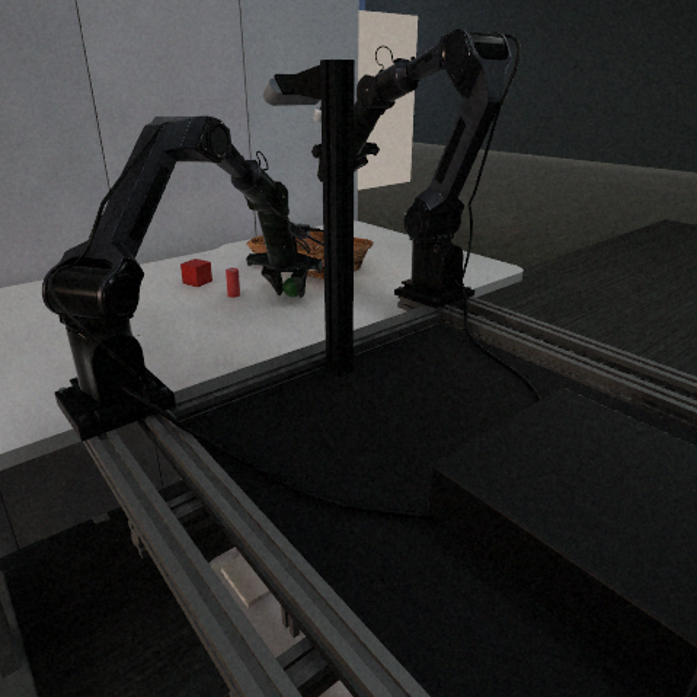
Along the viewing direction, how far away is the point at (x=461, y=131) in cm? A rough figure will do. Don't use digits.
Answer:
Eighty-seven centimetres.
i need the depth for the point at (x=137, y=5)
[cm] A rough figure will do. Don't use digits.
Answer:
One hundred twenty-one centimetres.
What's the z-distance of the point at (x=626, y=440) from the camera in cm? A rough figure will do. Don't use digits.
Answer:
Fifty-six centimetres.
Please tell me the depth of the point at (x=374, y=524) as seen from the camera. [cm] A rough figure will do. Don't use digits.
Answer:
Fifty-five centimetres.
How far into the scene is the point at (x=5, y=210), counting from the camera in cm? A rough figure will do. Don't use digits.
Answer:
One hundred twenty centimetres.
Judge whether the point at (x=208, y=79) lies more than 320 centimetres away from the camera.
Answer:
No.
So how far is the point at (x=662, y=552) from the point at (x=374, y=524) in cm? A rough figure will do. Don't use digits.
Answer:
Twenty-five centimetres.
